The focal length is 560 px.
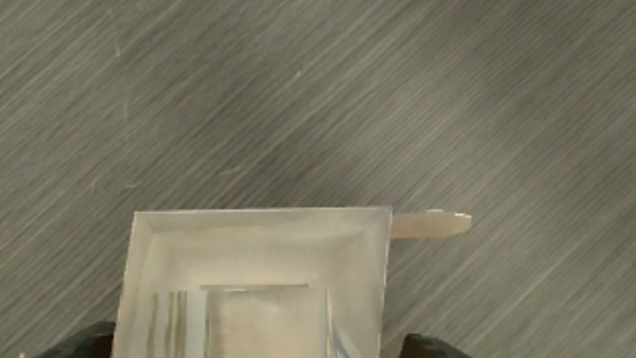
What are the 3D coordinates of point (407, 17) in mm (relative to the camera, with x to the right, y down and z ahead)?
(45, -81, 296)

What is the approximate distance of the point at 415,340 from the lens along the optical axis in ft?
0.441

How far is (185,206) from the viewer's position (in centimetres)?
26.9

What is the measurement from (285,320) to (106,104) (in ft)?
0.657

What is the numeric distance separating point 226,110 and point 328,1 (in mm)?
78

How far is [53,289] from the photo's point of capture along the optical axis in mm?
256

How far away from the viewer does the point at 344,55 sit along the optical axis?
0.290 metres

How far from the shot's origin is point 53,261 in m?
0.260

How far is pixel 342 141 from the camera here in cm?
27.9

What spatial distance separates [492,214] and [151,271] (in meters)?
0.187

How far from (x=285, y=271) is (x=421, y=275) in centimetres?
8.7

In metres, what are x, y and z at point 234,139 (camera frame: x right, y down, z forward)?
(-0.042, -0.019, 0.278)

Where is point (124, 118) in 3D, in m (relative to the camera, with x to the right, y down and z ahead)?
(-0.097, -0.030, 0.278)

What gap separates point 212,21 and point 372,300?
0.204 meters

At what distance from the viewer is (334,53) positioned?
0.952 ft

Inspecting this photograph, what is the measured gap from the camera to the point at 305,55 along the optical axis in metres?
0.289

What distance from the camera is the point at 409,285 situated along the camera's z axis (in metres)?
0.263

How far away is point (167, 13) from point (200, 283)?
146 mm
